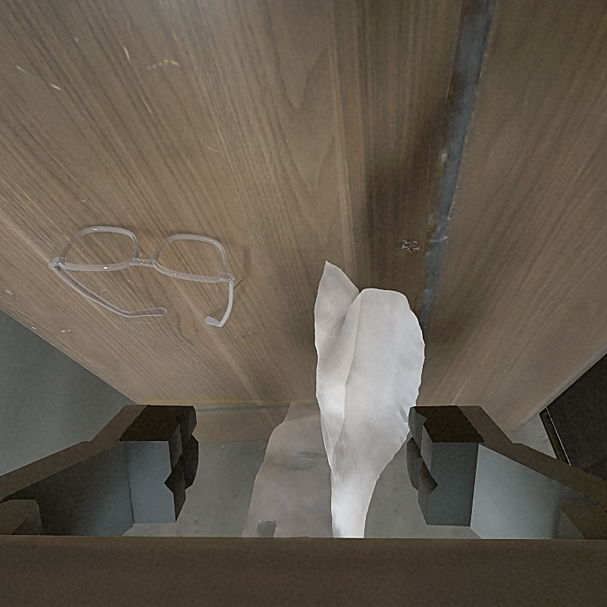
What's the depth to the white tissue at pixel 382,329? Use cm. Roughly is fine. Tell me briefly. Around 13cm.
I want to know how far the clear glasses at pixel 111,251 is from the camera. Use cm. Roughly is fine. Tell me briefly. Estimated at 32cm.
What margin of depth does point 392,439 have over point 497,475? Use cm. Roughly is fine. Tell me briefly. Depth difference is 6cm.
